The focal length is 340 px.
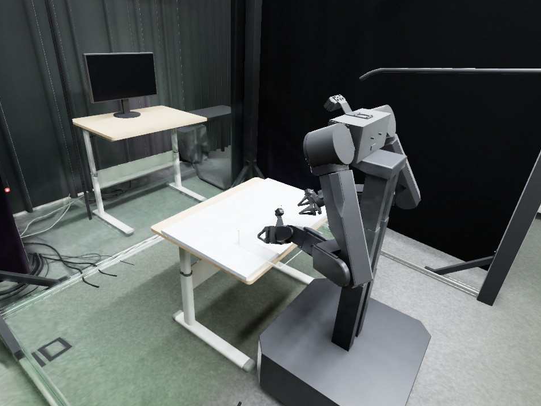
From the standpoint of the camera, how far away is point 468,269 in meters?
2.376

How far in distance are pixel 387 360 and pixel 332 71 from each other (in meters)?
1.899

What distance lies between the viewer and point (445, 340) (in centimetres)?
181.1

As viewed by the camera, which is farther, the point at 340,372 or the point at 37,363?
the point at 37,363

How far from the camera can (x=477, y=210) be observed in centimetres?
210.0

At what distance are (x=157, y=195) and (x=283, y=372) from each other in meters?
2.212

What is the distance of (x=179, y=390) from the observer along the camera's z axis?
149.0 centimetres

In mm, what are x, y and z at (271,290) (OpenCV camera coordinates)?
(7, 537, 2083)

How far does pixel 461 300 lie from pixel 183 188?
2414 mm

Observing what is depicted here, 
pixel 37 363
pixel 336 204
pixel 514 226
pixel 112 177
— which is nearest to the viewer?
pixel 336 204

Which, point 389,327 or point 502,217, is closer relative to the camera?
point 389,327

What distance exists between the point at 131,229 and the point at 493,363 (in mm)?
2393

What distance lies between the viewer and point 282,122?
286.7 cm

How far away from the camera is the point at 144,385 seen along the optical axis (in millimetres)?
1503

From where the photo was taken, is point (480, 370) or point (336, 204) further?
point (480, 370)

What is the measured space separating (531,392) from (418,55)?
6.111 feet

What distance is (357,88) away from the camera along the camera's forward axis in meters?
2.350

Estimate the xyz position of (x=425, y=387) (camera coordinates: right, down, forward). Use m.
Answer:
(0.716, 0.854, 1.562)

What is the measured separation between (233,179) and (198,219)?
1.578 meters

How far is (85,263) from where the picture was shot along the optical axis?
6.986 ft

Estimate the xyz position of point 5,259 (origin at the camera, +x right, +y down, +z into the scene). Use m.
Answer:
(-1.413, 0.300, 1.812)

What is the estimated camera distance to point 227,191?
1.964 meters

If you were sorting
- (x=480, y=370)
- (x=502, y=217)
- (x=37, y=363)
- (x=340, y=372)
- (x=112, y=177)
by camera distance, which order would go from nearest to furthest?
(x=340, y=372) → (x=37, y=363) → (x=480, y=370) → (x=502, y=217) → (x=112, y=177)
